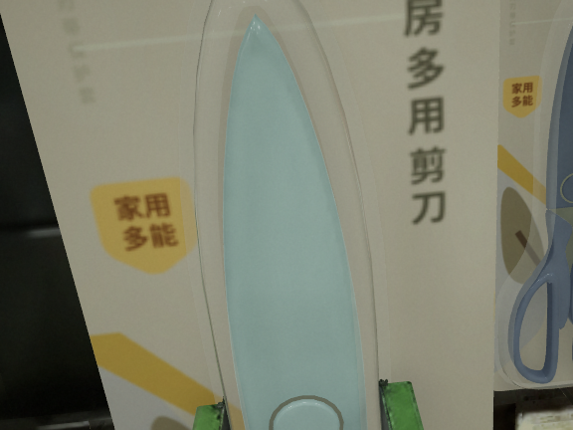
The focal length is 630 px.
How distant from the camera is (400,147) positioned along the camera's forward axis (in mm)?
131

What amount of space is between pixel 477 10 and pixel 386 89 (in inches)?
0.90

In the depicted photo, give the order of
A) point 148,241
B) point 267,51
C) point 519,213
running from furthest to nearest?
point 519,213
point 148,241
point 267,51

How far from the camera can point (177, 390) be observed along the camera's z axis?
0.15m

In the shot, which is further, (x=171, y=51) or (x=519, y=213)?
(x=519, y=213)

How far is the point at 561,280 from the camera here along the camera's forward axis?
35.9 cm

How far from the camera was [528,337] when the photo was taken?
382mm

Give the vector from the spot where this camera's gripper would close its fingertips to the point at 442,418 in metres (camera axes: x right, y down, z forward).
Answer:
(0.035, 0.000, 0.003)

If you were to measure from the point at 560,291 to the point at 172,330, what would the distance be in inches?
11.20

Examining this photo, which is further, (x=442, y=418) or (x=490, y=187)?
(x=442, y=418)

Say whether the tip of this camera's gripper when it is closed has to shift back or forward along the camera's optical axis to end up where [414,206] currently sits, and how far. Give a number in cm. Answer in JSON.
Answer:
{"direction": "back", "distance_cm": 1.9}

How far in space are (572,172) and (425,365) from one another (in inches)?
9.13

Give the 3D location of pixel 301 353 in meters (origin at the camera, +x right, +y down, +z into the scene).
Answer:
(0.004, 0.031, 0.142)

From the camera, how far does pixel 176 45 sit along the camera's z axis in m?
0.12

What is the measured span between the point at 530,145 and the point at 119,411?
0.27m

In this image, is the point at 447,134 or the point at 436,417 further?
the point at 436,417

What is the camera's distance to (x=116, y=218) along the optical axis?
13.7 centimetres

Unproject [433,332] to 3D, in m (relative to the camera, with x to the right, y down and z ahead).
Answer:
(0.035, 0.028, 0.149)

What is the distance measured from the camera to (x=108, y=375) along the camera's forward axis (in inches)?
5.99

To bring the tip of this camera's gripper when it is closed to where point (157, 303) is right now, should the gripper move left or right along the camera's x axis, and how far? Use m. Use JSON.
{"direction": "left", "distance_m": 0.034}

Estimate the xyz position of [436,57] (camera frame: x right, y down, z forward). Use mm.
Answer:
(30, -32, 124)

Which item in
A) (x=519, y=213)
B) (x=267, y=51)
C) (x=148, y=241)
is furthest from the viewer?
(x=519, y=213)

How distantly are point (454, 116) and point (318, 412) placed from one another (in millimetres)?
74

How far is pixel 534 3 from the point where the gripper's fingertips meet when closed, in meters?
0.26

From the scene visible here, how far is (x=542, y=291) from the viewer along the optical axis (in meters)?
0.37

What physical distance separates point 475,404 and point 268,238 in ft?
0.24

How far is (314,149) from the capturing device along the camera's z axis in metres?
0.12
